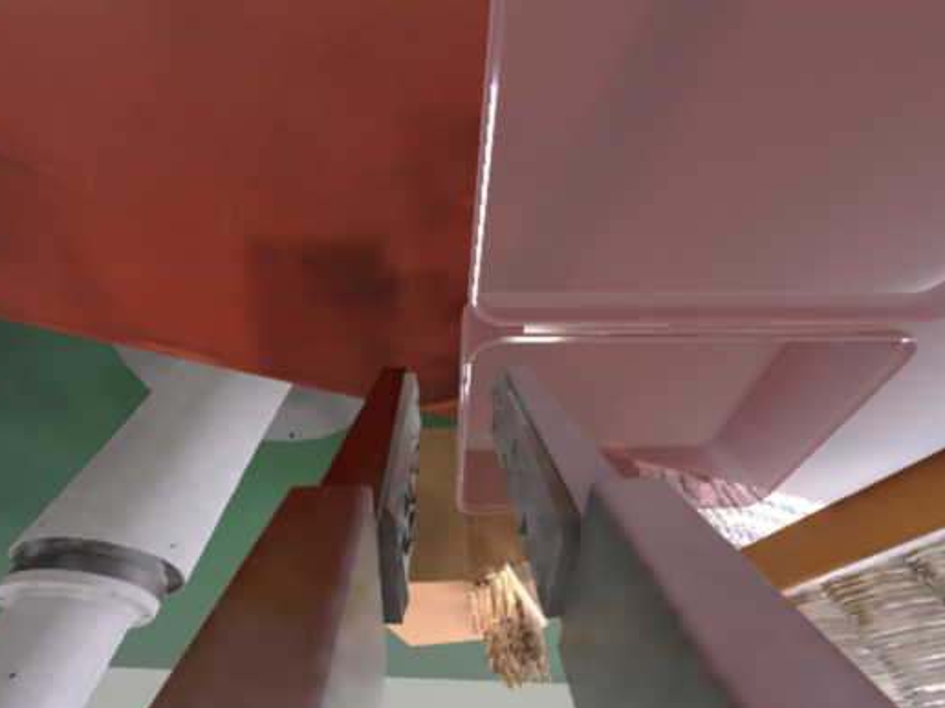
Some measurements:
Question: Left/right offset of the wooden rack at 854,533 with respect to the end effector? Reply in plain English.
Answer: The sideways correction needed to align the end effector with the wooden rack at 854,533 is 15.6 cm to the right.

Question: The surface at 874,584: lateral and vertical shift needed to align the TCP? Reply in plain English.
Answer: Lining up the fingers on the surface at 874,584 means moving them 16.2 cm to the right and 9.3 cm down.

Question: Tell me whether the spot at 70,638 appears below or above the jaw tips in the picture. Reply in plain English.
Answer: In the picture, the spot at 70,638 is below the jaw tips.

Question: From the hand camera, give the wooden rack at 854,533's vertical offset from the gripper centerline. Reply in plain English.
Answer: For the arm to point straight at the wooden rack at 854,533, its up/down shift in the gripper's own frame is 7.6 cm down.

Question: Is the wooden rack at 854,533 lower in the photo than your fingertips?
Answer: Yes.

